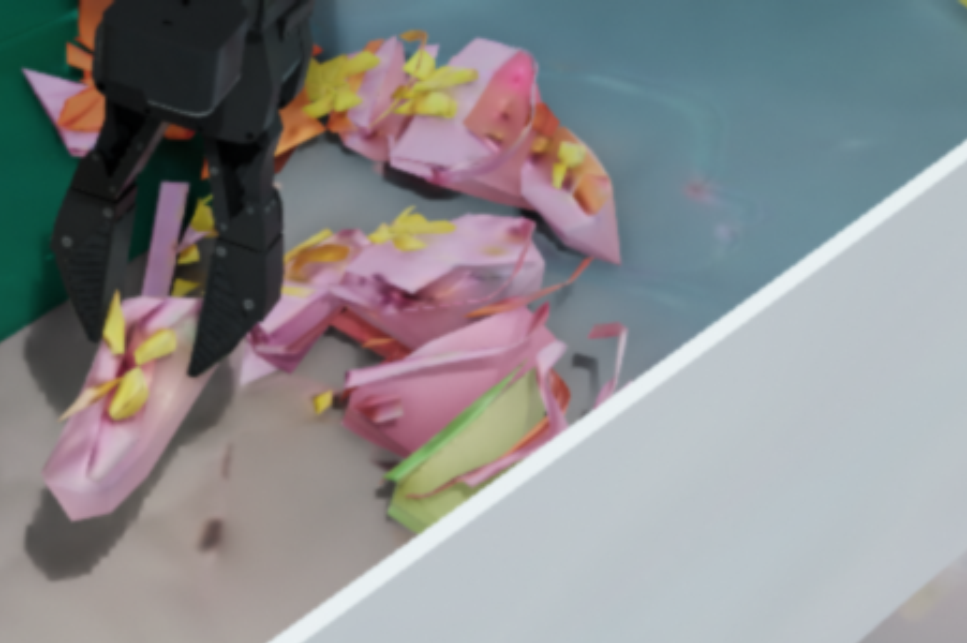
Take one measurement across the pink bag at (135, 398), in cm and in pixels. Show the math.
True span ~ 11.6 cm
Edge pixels: (83, 518), (180, 298)
Apparent span = sqrt((180 - 83)**2 + (518 - 298)**2) = 240 px
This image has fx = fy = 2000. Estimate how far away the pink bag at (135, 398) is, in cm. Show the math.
Distance from the camera = focal length * true span / apparent span = 2000 * 11.6 / 240 = 96.7 cm
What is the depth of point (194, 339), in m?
0.946
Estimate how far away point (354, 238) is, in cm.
116.2
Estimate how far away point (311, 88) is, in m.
1.235
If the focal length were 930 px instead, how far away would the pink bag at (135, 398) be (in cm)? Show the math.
Distance from the camera = focal length * true span / apparent span = 930 * 11.6 / 240 = 45.0 cm
